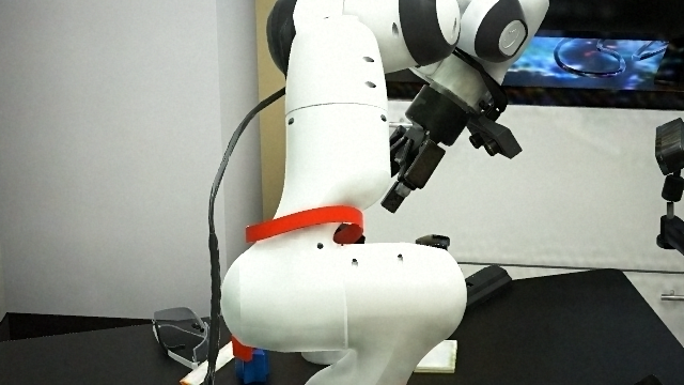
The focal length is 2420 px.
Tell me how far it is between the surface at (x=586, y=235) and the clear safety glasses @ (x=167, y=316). 1.46 metres
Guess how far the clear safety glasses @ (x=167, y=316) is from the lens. 3.28 metres
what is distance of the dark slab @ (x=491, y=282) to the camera 3.36 metres
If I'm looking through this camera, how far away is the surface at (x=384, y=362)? 2.52 metres
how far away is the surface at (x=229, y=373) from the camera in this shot 3.16 metres
